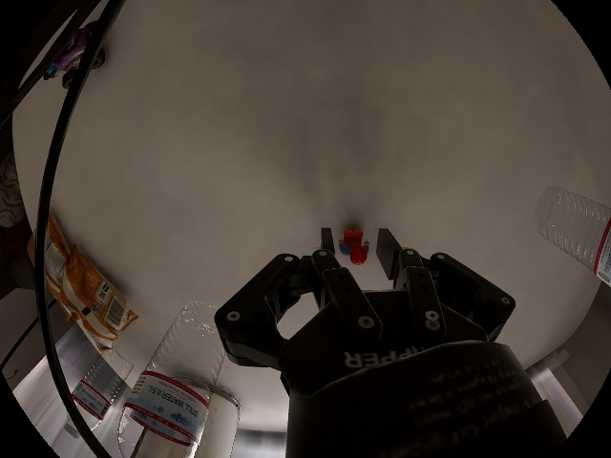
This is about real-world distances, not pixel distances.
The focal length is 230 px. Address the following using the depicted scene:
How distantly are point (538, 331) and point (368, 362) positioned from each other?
48.4 cm

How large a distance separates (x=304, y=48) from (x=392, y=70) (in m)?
0.07

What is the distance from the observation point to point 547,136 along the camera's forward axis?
137 mm

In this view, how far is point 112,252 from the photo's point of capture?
20.4cm

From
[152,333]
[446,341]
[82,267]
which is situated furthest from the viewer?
[152,333]

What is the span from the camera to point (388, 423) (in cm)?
2.8

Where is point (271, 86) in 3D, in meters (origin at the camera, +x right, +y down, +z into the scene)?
(-0.025, -0.104, 0.146)

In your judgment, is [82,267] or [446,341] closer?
[446,341]

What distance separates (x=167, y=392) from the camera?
0.11 metres

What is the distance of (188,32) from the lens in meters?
0.13

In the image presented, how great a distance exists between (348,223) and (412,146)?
0.264ft

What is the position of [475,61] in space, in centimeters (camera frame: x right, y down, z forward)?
(14.8, -14.5, 12.4)

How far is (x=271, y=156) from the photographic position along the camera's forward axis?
6.51 inches

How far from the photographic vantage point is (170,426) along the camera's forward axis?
0.303 feet

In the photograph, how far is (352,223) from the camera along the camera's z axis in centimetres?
18.2

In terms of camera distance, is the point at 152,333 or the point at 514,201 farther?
the point at 152,333

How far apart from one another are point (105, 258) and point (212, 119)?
0.22 metres
